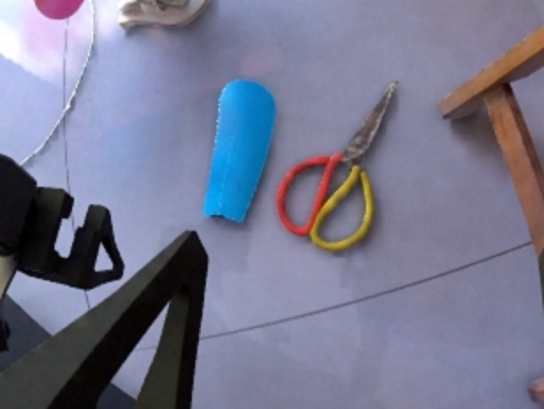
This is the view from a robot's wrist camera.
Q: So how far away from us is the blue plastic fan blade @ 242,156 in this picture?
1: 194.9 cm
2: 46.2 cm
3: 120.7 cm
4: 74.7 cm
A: 2: 46.2 cm
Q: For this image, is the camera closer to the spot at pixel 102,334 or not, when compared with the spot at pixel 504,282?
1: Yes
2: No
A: 1: Yes
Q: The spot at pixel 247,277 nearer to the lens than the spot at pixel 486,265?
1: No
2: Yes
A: 1: No
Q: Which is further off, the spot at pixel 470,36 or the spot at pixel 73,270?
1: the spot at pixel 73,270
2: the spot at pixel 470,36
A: 2: the spot at pixel 470,36
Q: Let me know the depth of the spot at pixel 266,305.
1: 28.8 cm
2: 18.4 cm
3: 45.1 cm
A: 3: 45.1 cm
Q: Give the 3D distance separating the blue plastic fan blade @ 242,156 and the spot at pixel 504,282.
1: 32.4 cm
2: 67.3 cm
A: 1: 32.4 cm
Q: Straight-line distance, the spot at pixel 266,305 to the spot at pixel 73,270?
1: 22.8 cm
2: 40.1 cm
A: 1: 22.8 cm
